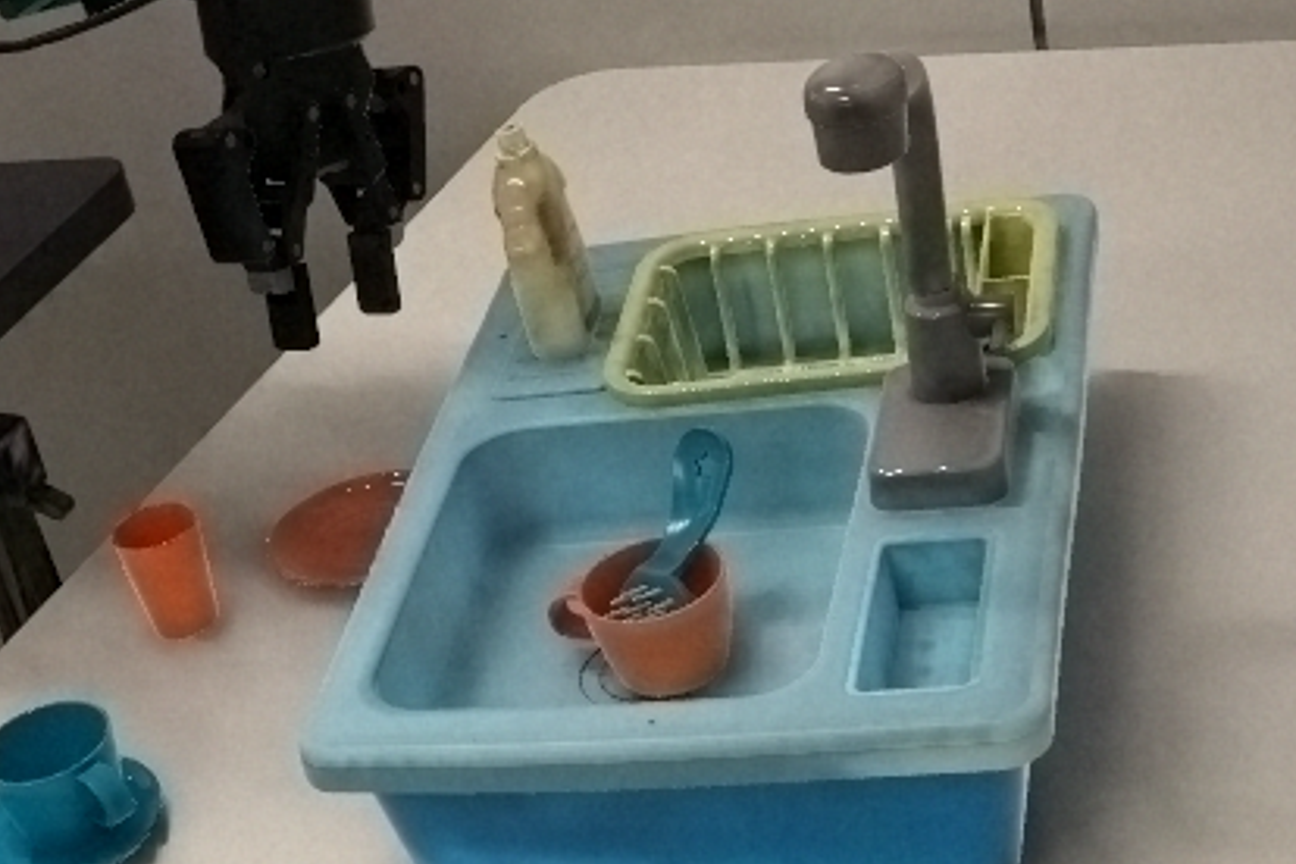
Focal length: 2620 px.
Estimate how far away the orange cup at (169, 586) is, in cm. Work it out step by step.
True span ≈ 6.3 cm
Endpoints: (149, 507), (182, 638)
Span in pixels = √((182 − 149)² + (638 − 507)²) = 135 px
Depth = focal length × true span ÷ span in pixels = 2620 × 6.3 ÷ 135 = 122.3 cm
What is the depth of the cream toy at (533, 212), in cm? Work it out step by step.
True span ≈ 10.1 cm
Endpoints: (508, 122), (574, 356)
Span in pixels = √((574 − 508)² + (356 − 122)²) = 243 px
Depth = focal length × true span ÷ span in pixels = 2620 × 10.1 ÷ 243 = 108.9 cm
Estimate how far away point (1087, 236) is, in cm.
110.4
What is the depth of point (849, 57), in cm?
82.2
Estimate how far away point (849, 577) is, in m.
0.94
